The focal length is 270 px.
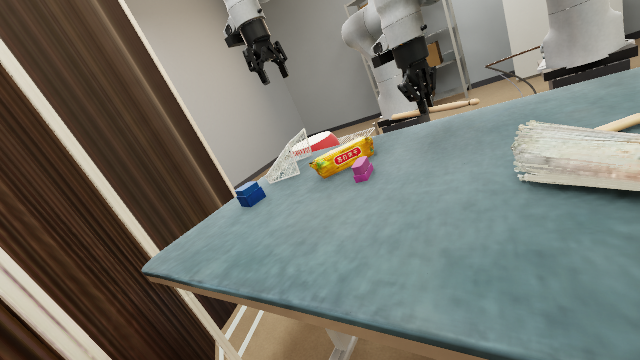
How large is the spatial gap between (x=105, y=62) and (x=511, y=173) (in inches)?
52.95

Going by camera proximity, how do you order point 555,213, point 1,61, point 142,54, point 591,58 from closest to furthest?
point 555,213
point 591,58
point 1,61
point 142,54

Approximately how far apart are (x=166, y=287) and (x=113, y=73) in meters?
0.839

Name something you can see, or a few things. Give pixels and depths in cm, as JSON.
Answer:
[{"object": "blue toy block", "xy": [249, 198], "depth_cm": 80.7}, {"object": "white mesh wedge", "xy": [278, 166], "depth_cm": 106.3}, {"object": "purple toy block", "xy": [362, 171], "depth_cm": 62.2}, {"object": "yellow biscuit pack", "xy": [336, 163], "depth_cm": 74.9}, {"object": "drumstick", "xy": [447, 108], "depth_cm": 62.4}]

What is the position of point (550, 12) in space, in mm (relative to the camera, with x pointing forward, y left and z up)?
(695, -595, 432)

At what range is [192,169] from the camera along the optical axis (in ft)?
4.123

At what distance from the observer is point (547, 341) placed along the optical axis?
0.206m

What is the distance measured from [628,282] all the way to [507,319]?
0.097m

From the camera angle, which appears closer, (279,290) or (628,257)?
(628,257)

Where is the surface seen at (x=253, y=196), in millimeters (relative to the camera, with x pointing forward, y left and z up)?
(816, 202, -50)

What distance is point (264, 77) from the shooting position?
0.758 metres

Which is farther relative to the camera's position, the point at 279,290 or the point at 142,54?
the point at 142,54

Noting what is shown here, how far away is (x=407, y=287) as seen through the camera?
0.306m

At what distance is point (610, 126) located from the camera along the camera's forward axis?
15.65 inches

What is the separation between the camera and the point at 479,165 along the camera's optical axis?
0.478 m

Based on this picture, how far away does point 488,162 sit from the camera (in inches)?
18.68

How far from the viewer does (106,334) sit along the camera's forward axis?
0.596 meters

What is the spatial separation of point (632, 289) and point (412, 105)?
2.738 ft
